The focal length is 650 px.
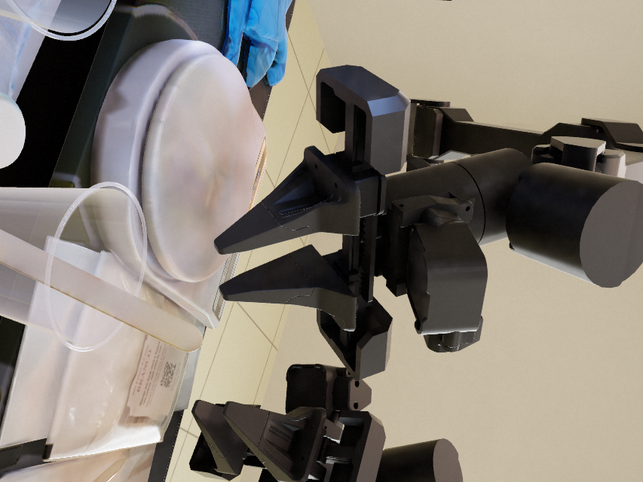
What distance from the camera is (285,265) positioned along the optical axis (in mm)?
387

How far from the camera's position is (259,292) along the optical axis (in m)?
0.362

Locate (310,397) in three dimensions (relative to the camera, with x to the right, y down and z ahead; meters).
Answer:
(-0.009, 0.135, 0.565)

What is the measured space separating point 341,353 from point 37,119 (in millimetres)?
267

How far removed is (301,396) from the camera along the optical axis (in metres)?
0.572

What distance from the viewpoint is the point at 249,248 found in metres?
0.345

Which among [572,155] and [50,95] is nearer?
[572,155]

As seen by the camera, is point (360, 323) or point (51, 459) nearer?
point (51, 459)

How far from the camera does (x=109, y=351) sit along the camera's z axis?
0.382 metres

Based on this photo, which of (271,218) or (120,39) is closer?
(271,218)

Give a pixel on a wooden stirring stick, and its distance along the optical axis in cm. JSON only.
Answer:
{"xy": [112, 306], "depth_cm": 29.7}

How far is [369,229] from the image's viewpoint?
367 mm

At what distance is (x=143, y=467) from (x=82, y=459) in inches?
3.32

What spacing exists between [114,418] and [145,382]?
0.033m

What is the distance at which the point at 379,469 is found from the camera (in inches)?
21.82

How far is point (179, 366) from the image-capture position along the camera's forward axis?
465 millimetres

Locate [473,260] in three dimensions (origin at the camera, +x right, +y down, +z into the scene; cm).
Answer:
(7.5, 1.0, 32.3)

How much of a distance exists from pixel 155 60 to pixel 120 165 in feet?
0.217
